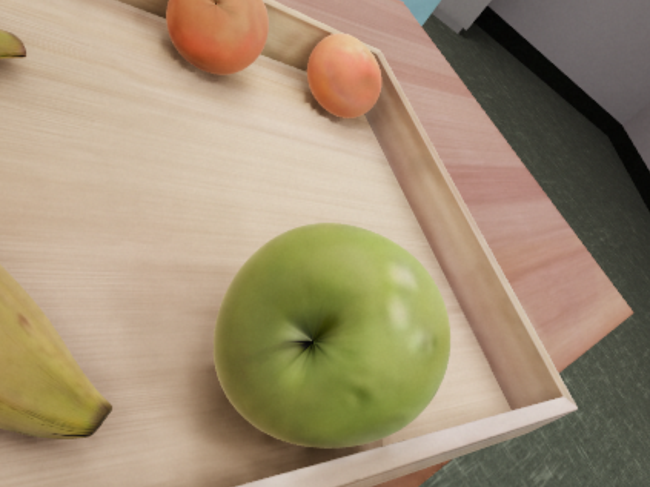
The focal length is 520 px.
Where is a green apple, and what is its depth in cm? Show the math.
Position in the image: (329, 326)
Edges: (213, 335), (449, 335)
Apparent span = 449 - 213 = 236 px
Physical span ≈ 7.5 cm
Distance from the camera = focal length × physical span / apparent span = 520 × 7.5 / 236 = 16.5 cm
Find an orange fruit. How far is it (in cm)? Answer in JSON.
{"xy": [234, 22], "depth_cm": 27.1}
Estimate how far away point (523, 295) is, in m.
0.393
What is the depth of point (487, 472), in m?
0.992
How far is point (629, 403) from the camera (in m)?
1.531
